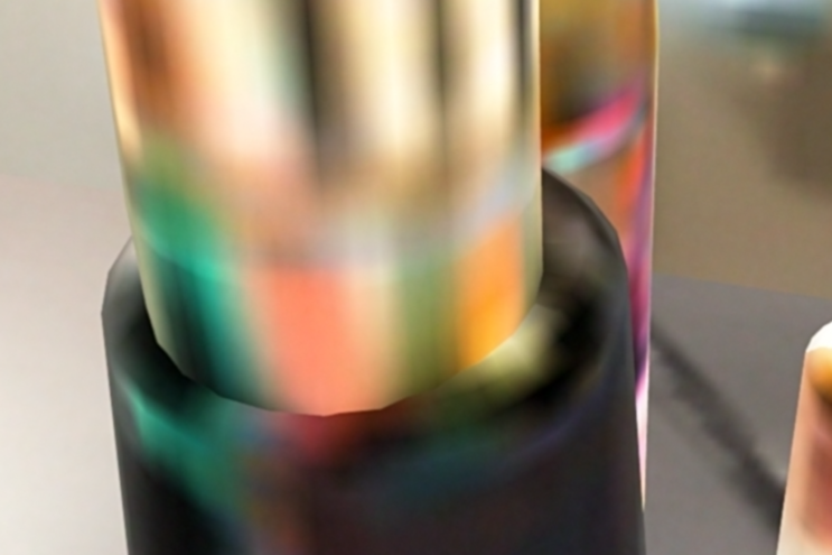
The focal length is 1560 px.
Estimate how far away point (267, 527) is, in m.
0.133
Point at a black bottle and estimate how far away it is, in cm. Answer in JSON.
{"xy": [349, 59], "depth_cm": 11.1}
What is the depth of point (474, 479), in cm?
13.2
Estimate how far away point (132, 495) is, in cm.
14.4
